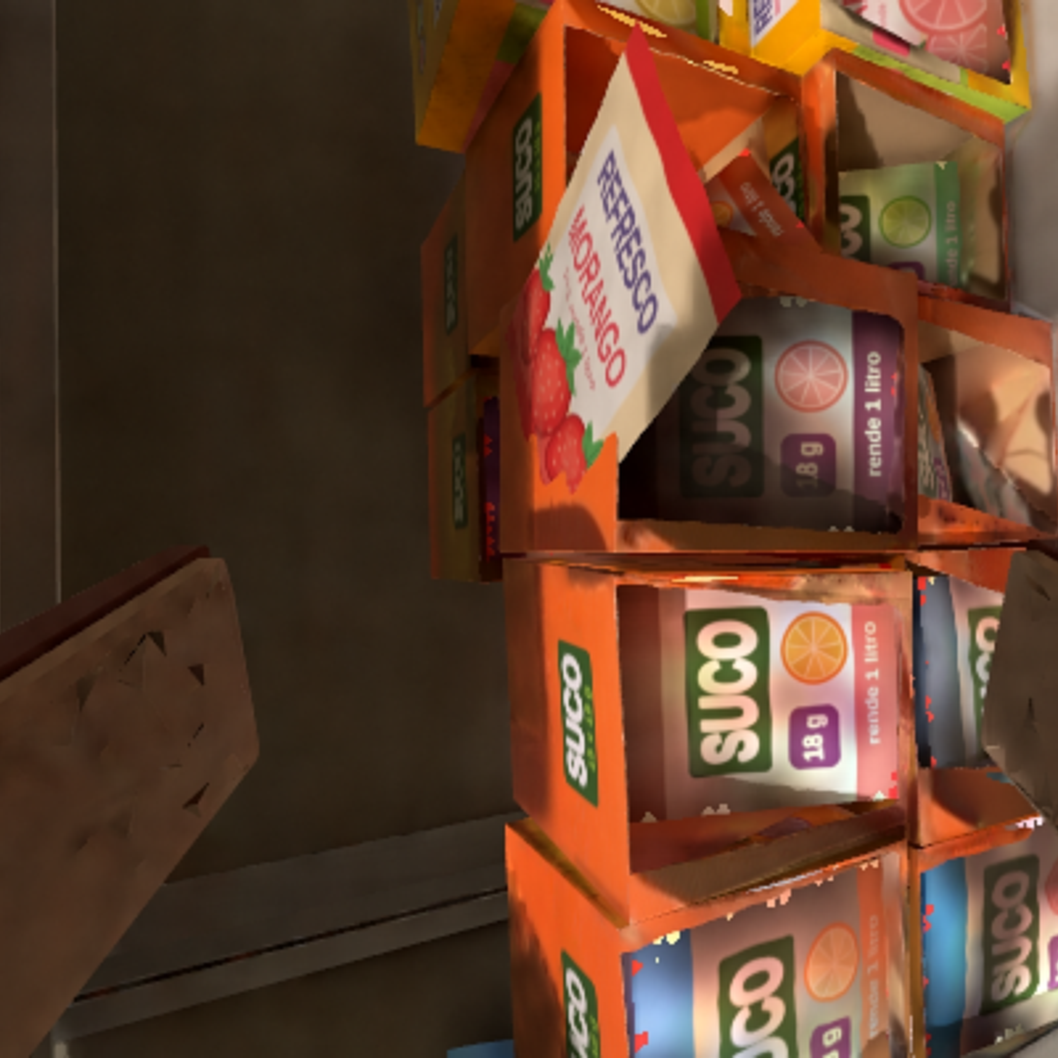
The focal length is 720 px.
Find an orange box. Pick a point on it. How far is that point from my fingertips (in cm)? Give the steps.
Where the fingertips would meet: pixel (624, 655), depth ≈ 7.3 cm
Orange box: pixel (636, 699), depth ≈ 21.5 cm
Forward = object depth - fingertip depth = 21.5 - 7.3 = 14.2 cm
Right of the fingertips ≈ 0.2 cm
Down from the fingertips ≈ 3.9 cm
Distance = sqrt(forward^2 + right^2 + down^2) = sqrt(14.2^2 + 0.2^2 + 3.9^2) = 14.7 cm
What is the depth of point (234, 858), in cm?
40.1
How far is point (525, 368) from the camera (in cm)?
23.1
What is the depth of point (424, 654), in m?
0.454
